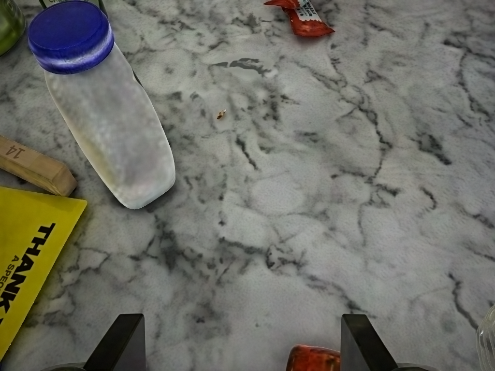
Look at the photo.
For the red sachet at pixel <300, 16>, what's the left/right correction for the gripper? A rough figure will do.

5 cm right.

The wooden block, left or right of the fingertips, and how much? A rough figure will do.

15 cm left.

Point <2, 370> and the white bottle at pixel <109, 138>, which one is more close to the robot fingers?

The white bottle at pixel <109, 138>.

Looking through the gripper camera, what's the vertical distance between the gripper's aim line and point <186, 110>? A rough figure will do.

7 cm up.

